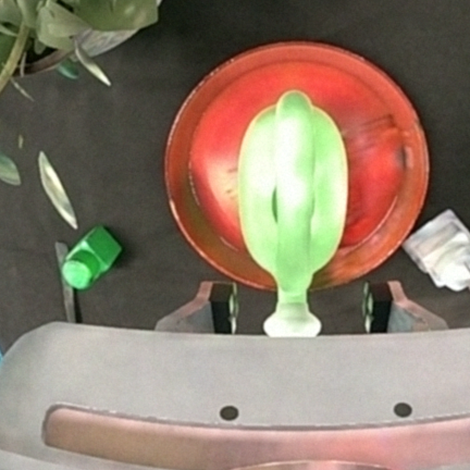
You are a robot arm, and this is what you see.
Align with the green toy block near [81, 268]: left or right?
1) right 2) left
2
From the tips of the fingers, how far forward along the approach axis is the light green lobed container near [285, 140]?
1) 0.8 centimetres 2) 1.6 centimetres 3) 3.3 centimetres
3
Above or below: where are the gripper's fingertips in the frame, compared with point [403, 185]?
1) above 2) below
2
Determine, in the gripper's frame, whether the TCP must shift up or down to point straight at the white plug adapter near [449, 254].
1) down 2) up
1
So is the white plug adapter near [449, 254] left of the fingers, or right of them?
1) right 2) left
1
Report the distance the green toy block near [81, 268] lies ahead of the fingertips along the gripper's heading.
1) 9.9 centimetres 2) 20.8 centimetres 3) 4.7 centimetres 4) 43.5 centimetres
1
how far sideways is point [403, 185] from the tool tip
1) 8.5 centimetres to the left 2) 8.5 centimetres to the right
2
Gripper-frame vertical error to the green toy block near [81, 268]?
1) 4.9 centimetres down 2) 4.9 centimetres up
1
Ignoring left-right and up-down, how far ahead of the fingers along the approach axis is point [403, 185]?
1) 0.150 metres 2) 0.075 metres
1
